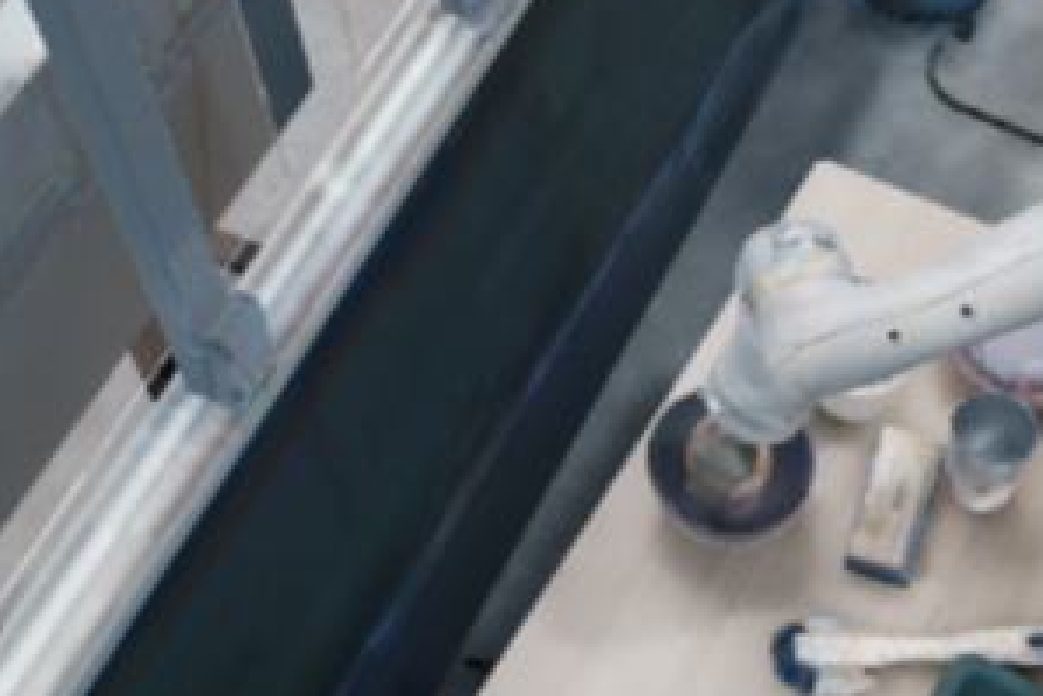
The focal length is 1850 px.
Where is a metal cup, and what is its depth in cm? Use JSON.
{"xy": [981, 431], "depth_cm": 157.9}
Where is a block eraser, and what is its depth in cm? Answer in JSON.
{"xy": [890, 533], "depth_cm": 155.4}
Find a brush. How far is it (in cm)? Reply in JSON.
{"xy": [834, 652], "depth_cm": 149.6}
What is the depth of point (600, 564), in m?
1.60
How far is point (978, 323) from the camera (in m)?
1.26
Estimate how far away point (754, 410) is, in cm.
139.8
